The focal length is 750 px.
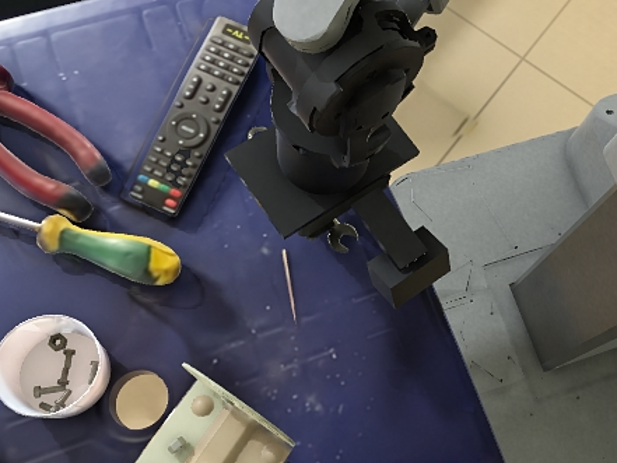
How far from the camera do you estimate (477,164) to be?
1.041 m

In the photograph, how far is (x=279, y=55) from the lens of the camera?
0.342 m

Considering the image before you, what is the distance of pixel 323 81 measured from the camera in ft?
1.053

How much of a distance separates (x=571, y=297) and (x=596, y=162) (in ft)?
0.813

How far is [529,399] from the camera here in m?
0.937

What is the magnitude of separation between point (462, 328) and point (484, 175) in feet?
0.719

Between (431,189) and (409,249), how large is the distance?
1.998 feet

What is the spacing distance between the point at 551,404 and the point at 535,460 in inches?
2.86

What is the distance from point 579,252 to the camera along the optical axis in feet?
2.458

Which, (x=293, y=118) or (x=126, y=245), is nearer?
(x=293, y=118)

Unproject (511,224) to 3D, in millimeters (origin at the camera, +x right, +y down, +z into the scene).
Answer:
(277, -10, 1011)

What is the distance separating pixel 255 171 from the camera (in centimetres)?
46.2

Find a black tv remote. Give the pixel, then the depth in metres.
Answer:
[172, 178], 0.567 metres

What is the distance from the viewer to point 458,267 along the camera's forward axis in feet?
3.253

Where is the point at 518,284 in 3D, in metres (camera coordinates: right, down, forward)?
(0.269, 0.068, 0.951)

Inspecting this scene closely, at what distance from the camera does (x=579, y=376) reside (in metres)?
0.948

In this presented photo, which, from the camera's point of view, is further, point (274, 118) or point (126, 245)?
point (126, 245)
